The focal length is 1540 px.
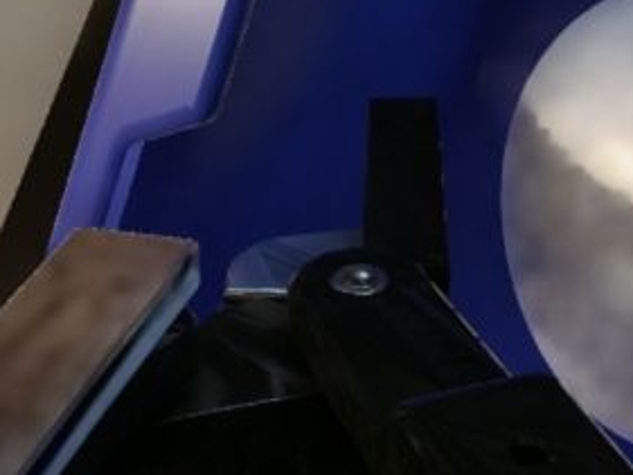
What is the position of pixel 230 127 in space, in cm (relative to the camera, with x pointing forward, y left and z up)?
(16.1, 0.9, 1.2)

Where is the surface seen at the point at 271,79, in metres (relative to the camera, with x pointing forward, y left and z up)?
(0.164, 0.005, 0.017)

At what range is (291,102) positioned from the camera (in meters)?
0.17

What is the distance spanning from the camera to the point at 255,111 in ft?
0.54

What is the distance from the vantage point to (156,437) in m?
0.12

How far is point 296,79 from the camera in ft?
0.55

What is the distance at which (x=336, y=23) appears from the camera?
171mm

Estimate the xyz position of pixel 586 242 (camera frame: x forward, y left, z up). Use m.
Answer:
(0.161, -0.028, 0.000)

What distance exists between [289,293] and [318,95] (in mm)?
57

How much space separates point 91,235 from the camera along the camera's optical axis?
0.398 feet

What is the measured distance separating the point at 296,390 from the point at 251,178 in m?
0.06

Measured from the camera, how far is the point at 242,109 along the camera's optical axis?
162 millimetres

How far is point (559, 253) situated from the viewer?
164 millimetres

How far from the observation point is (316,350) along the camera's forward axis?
0.12 metres
